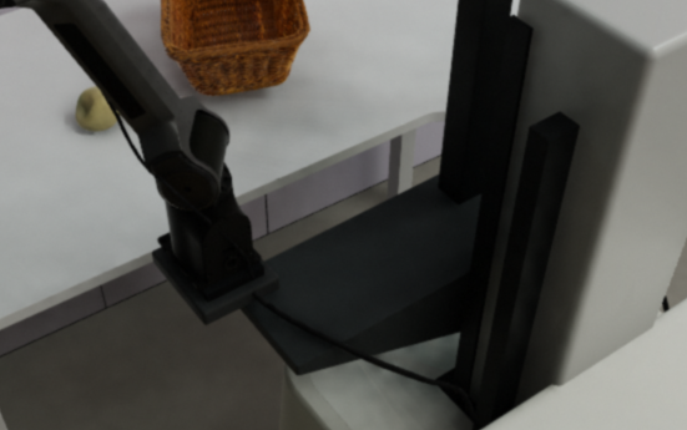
Going straight from the brown wicker basket at (256, 38) to the spot at pixel (150, 267) covers 0.81 metres.
The range offset of the spot at pixel (150, 267) beyond the brown wicker basket at (256, 38) is 0.66 metres.
The Euclidean distance from the spot at pixel (33, 115) to the spot at pixel (287, 370) measures 0.50 metres.
In camera coordinates, the spot at pixel (3, 261) has a depth of 1.14 metres.
